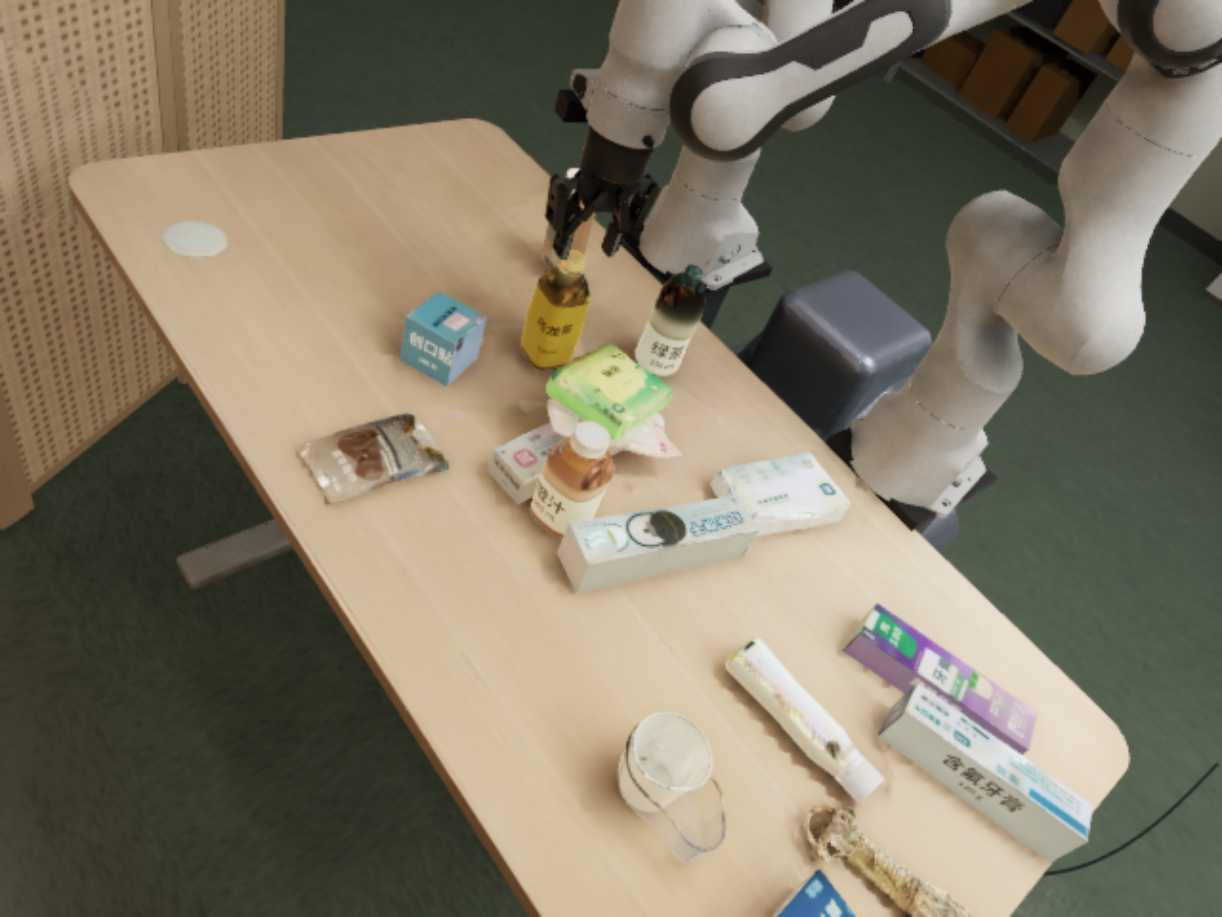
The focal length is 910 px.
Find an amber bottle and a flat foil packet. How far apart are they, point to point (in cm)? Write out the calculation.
Amber bottle: pixel (562, 486), depth ≈ 97.5 cm
Flat foil packet: pixel (359, 459), depth ≈ 100.8 cm
Gap across the image ≈ 22.9 cm
Depth gap = 100.8 − 97.5 = 3.3 cm
Distance = √(gap across the image² + depth gap²) = √(22.9² + 3.3²) = 23.1 cm
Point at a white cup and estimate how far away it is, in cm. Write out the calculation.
Location: (659, 767)
Edges: (647, 716), (688, 790)
Size in the image = √((688 − 647)² + (790 − 716)²) = 85 px
Physical size ≈ 7.4 cm
Depth = focal length × physical size ÷ size in the image = 910 × 7.4 ÷ 85 = 79.2 cm
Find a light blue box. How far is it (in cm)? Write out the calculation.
Location: (436, 333)
Edges: (422, 372), (460, 304)
Size in the image = √((460 − 422)² + (372 − 304)²) = 78 px
Physical size ≈ 9.8 cm
Depth = focal length × physical size ÷ size in the image = 910 × 9.8 ÷ 78 = 114.3 cm
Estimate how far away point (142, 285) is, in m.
1.117
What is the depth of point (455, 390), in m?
1.146
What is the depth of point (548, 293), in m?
1.134
